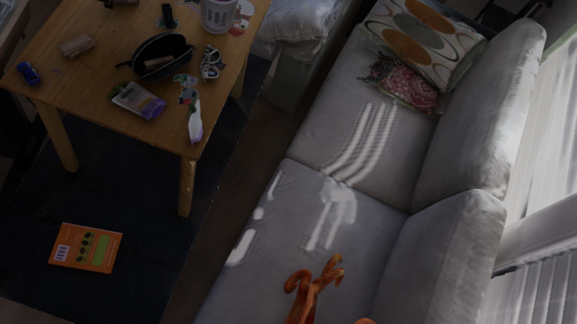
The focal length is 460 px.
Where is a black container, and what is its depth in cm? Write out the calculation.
Location: (161, 49)
Edge pixels: (135, 73), (185, 39)
Apparent span = sqrt((185 - 135)^2 + (73 - 39)^2) = 60 px
True span ≈ 16.3 cm
Depth = focal length * true span / apparent span = 460 * 16.3 / 60 = 125.0 cm
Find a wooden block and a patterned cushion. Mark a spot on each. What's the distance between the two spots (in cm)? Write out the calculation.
Wooden block: at (75, 45), depth ≈ 115.3 cm
Patterned cushion: at (394, 22), depth ≈ 200.5 cm
Difference across the image ≈ 104.1 cm
Depth difference = 200.5 - 115.3 = 85.2 cm
Straight-line distance = sqrt(difference across the image^2 + depth difference^2) = sqrt(104.1^2 + 85.2^2) = 134.5 cm
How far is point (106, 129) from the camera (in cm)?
167.9
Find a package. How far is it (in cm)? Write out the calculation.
Location: (155, 106)
Edge pixels: (119, 89), (160, 113)
Apparent span = sqrt((160 - 119)^2 + (113 - 89)^2) = 48 px
True span ≈ 11.4 cm
Depth = focal length * true span / apparent span = 460 * 11.4 / 48 = 109.2 cm
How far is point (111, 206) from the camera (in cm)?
156.5
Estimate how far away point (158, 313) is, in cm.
145.5
